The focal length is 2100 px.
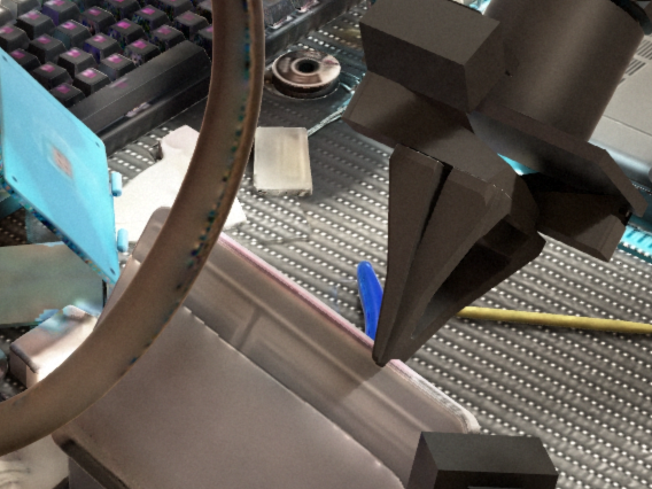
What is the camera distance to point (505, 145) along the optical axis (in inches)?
31.08

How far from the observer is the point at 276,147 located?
1093 millimetres

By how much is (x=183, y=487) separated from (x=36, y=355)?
0.151 metres

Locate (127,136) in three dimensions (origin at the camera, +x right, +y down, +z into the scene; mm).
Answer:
(-103, -57, 1098)

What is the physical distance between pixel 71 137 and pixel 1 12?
6.73 inches

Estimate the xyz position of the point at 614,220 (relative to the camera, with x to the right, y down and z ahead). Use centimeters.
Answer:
(10.6, -0.9, 77.1)

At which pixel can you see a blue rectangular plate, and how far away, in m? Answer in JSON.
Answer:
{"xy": [41, 147], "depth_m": 0.960}

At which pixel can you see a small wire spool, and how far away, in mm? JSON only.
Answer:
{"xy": [292, 75], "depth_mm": 1143}

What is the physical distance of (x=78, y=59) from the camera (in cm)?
112.2

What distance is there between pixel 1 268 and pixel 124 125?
0.122 metres

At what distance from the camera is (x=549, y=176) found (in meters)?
0.805

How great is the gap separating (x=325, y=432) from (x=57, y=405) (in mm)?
154

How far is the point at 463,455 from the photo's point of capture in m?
0.688

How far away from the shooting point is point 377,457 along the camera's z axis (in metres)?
0.767

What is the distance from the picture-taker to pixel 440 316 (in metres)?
0.781

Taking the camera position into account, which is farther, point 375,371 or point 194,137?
point 194,137

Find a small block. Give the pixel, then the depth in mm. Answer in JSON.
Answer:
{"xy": [290, 150], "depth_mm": 1091}

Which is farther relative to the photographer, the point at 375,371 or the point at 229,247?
the point at 229,247

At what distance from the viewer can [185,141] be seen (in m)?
1.097

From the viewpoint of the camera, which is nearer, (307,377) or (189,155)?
(307,377)
